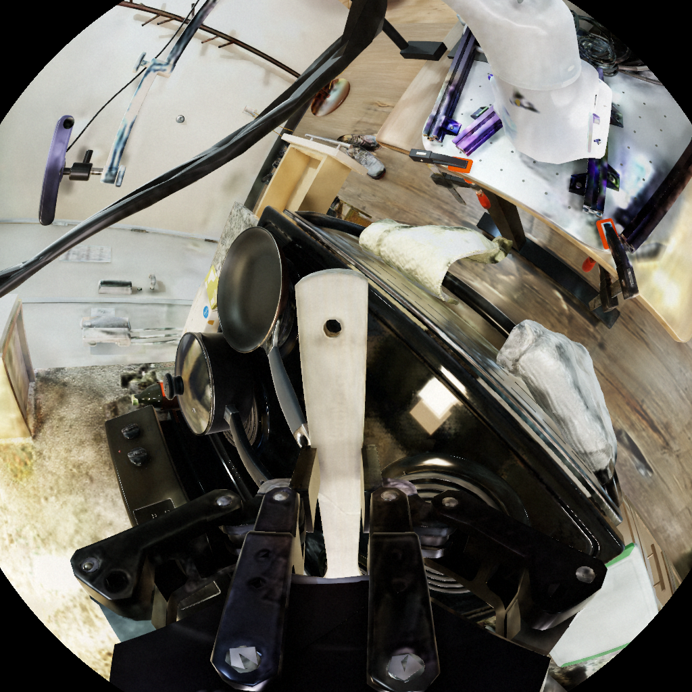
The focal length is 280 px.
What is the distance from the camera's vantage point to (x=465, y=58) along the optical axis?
0.298 meters

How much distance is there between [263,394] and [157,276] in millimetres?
1291

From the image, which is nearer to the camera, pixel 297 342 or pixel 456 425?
pixel 456 425

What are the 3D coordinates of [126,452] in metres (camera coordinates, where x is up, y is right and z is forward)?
(-0.252, -0.520, 0.495)

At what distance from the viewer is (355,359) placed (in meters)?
0.106

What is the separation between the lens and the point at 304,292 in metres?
0.099

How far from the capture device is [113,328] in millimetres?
797

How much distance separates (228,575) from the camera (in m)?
0.404

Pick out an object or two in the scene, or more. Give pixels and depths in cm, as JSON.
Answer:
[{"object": "stove burner coil", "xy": [427, 474], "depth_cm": 29.5}, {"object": "black pot", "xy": [233, 404], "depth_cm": 46.5}, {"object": "clear glass lid", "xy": [191, 401], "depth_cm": 45.4}, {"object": "spatula", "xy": [338, 463], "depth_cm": 12.3}, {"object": "cream towel", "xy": [432, 255], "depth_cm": 35.1}, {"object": "grey frying pan", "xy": [265, 282], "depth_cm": 46.4}]

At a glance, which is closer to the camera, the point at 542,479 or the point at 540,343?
the point at 542,479

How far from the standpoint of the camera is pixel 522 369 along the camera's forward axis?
11.31 inches

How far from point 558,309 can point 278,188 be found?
1.064 m

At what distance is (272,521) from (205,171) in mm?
100

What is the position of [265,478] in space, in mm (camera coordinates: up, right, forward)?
(-178, -108, 343)

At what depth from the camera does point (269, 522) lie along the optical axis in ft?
0.215

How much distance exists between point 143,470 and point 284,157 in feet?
2.777

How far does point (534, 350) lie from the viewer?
27.3 cm

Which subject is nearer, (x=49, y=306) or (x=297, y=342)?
(x=297, y=342)
